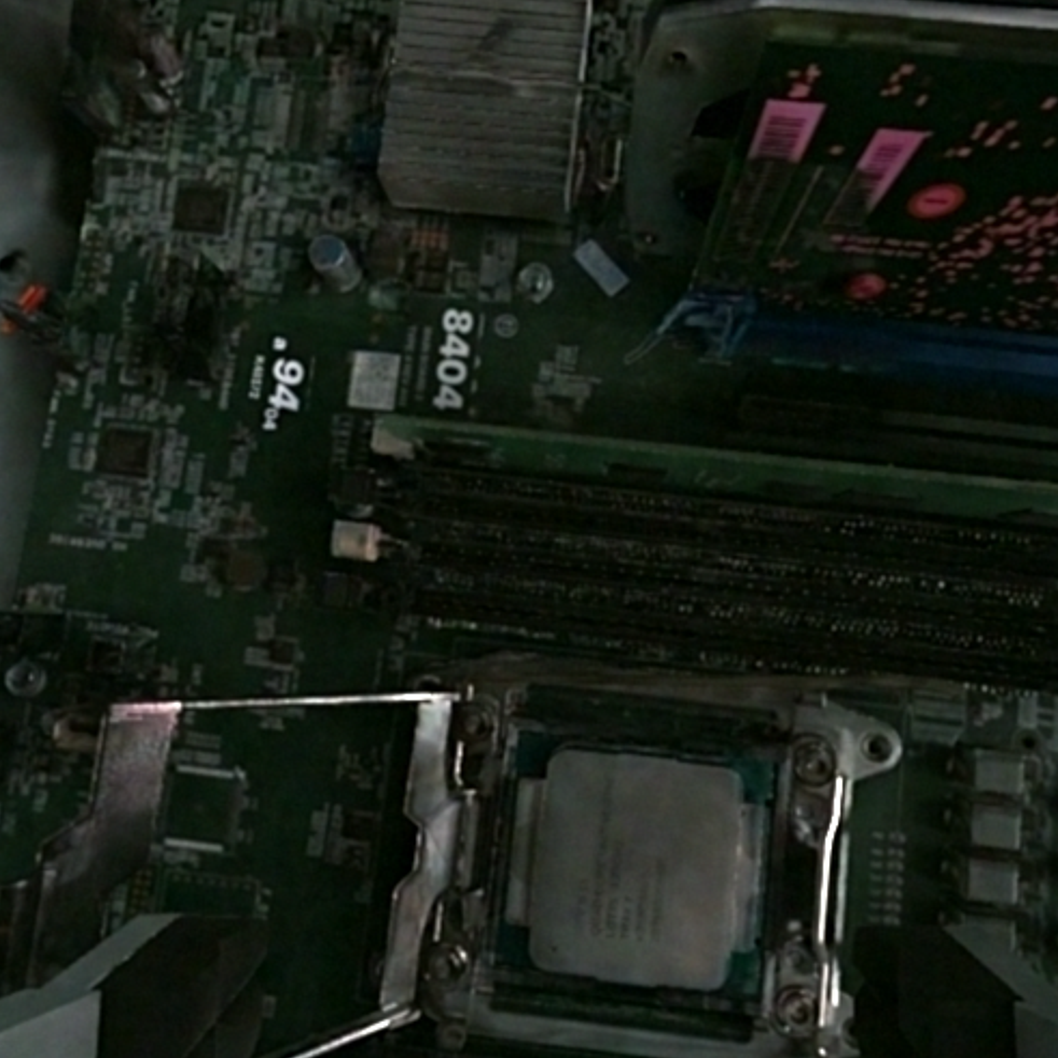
Q1. 0.09 metres of clearance, enough for the cpu?
[A] No
[B] Yes
A1. B

